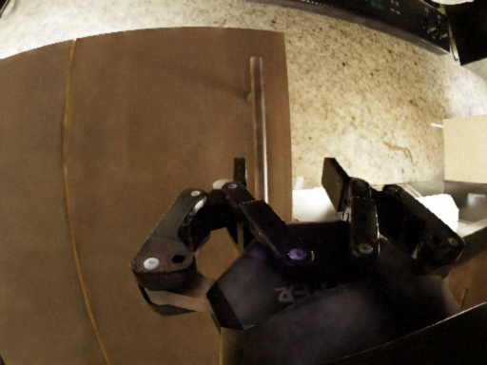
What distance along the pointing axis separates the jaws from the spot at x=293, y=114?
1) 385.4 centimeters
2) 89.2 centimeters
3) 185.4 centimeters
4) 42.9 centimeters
4)
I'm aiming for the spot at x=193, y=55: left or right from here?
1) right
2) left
2)
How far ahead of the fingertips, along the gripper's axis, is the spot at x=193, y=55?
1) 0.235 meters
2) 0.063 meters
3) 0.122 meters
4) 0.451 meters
3)
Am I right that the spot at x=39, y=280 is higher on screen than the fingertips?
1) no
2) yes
1)
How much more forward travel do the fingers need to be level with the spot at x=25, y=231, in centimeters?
0.5 centimeters
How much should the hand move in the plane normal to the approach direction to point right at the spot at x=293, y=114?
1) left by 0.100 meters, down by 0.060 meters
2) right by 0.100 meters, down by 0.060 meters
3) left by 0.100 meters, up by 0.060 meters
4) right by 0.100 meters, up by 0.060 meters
2)
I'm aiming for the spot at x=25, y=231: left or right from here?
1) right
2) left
2)
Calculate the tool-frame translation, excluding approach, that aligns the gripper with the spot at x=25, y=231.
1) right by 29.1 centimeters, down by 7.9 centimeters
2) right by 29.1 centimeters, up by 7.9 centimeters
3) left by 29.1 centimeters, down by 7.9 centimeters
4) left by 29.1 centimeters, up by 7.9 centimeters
3)
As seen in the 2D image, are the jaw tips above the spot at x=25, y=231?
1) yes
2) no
1)
